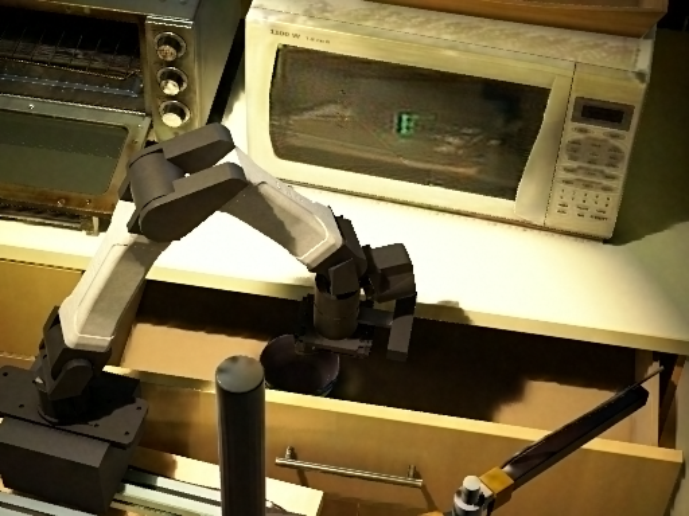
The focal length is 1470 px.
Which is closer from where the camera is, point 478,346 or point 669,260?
point 669,260

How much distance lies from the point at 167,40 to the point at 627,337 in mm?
732

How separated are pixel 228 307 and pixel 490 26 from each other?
24.96 inches

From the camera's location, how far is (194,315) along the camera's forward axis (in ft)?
7.345

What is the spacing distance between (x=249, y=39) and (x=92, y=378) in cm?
48.8

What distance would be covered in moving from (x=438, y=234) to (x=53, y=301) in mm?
558

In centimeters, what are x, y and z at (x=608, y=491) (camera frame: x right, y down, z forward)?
(34.8, 30.7, 193.7)

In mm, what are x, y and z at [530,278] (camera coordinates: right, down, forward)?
(255, 29, 2013)

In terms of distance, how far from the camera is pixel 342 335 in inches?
73.42

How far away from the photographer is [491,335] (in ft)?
7.322

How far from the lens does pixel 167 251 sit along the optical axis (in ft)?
6.640

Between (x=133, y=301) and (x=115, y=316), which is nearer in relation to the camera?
(x=115, y=316)

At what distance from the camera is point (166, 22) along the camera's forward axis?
6.424ft

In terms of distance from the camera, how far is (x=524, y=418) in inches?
83.84

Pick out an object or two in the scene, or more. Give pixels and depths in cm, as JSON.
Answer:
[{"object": "white microwave", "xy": [440, 140], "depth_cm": 196.4}]

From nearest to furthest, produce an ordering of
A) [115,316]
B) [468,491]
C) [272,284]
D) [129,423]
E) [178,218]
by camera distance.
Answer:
[468,491] < [178,218] < [115,316] < [129,423] < [272,284]

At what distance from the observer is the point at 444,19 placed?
1900 millimetres

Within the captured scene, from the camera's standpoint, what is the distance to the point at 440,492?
78.81 inches
